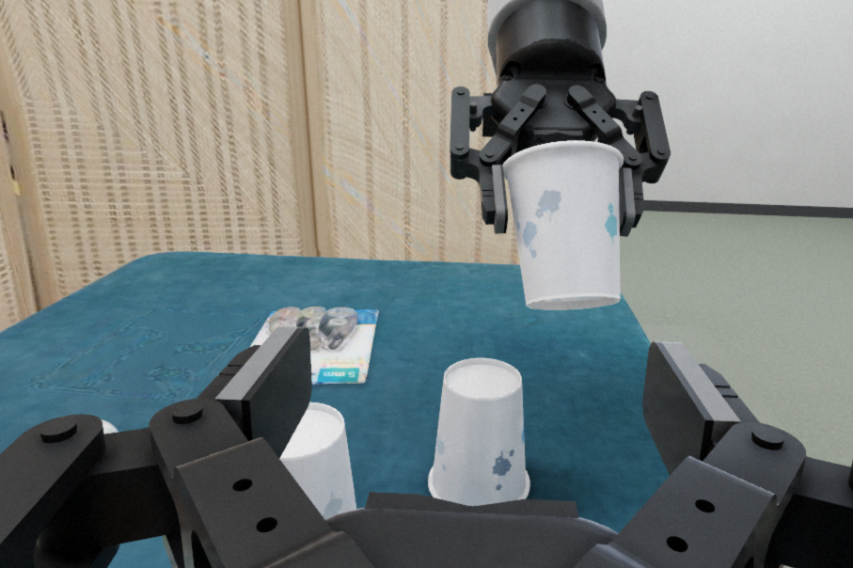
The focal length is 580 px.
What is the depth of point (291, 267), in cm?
84.5
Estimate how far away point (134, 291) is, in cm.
74.0
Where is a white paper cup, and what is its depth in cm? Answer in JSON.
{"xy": [547, 212], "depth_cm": 31.7}
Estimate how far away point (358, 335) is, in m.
0.634
